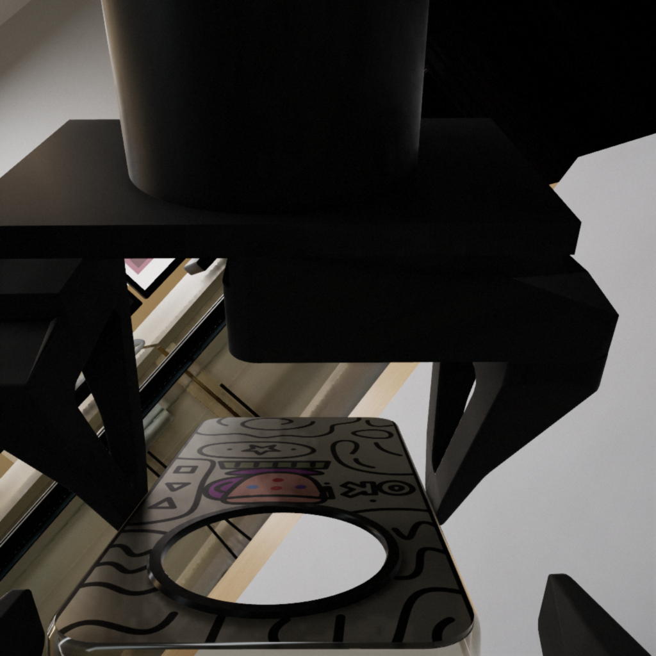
Q: What forward distance along the gripper's axis separates the fingertips from pixel x=559, y=535? (Unit: inches) No need to be exact. Leave out the unit.
A: 8
Q: What forward distance along the gripper's axis separates the fingertips from pixel x=325, y=436? (Unit: inches) No need to be exact. Leave out the unit.
A: 5
Q: Where's the rounded rectangular slab at x=415, y=580 relative to the claw, left or right?
A: right
Q: For alignment with pixel x=559, y=535, what lateral step should the arm take? (Unit: inches) No need to be exact.
A: right 6
Q: Please report the distance between the fingertips and pixel x=352, y=138. (Unit: inches) No need to be exact. Leave out the unit.
A: 3
Q: Tell me the distance from the viewpoint to the rounded rectangular slab at x=415, y=580. (Unit: inches) No need to be exact. Leave out the unit.
A: 5
